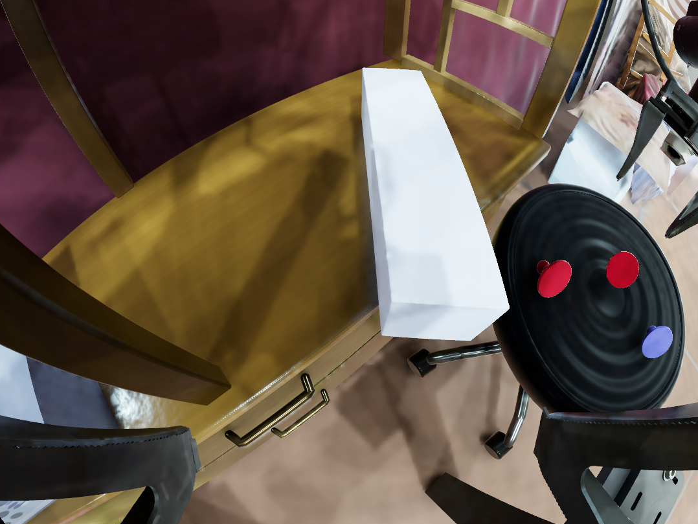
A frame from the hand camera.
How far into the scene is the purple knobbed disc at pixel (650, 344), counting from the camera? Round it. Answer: 21cm
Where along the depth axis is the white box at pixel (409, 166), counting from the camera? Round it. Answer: 18cm
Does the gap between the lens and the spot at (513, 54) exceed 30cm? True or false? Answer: True
